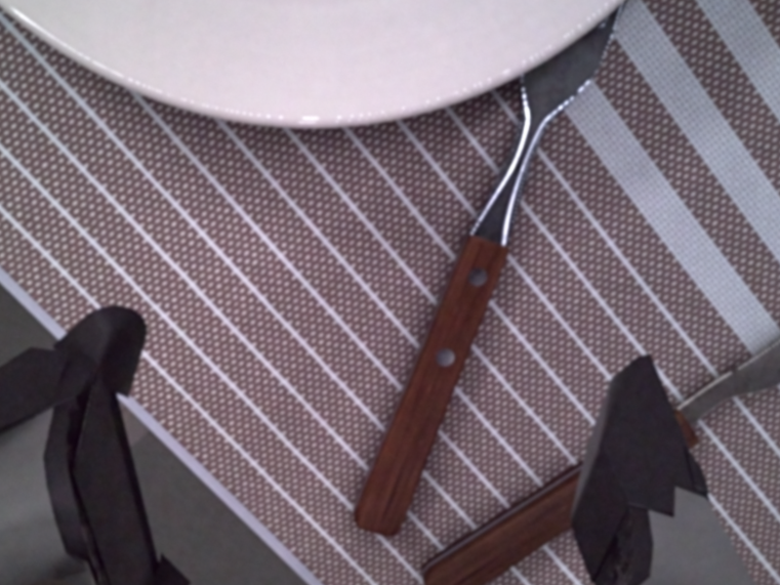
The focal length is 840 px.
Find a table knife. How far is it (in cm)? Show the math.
Pixel: (543, 512)
Opposite edges: (498, 513), (526, 557)
Size in pixels = √((526 - 498)² + (557 - 513)²) = 52 px
Physical size ≈ 1.6 cm
Distance = focal length × physical size / size in pixels = 840 × 1.6 / 52 = 25.8 cm
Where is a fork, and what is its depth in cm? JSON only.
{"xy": [458, 318], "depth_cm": 24.7}
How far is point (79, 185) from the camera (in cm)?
24.2
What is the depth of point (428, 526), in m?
0.276
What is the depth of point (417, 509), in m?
0.274
